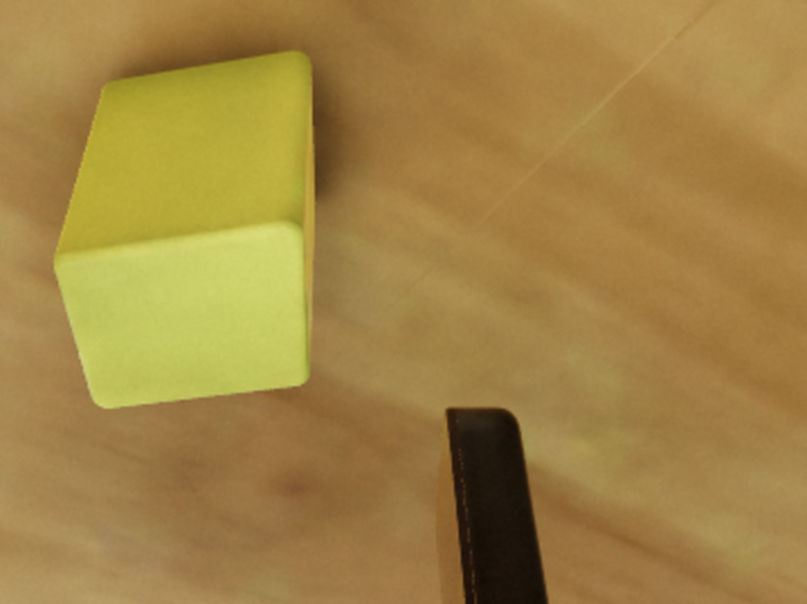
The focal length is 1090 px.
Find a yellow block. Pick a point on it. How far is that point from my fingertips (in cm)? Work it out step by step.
Where the fingertips would meet: pixel (183, 426), depth ≈ 11.7 cm
Yellow block: pixel (180, 189), depth ≈ 12.6 cm
Forward = object depth − fingertip depth = 12.6 − 11.7 = 0.9 cm
Right of the fingertips ≈ -0.2 cm
Down from the fingertips ≈ -2.5 cm
Total distance = √(forward² + right² + down²) = √(0.9² + (-0.2)² + (-2.5)²) = 2.7 cm
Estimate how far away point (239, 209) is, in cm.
12.1
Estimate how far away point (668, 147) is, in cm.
15.5
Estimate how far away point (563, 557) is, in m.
0.228
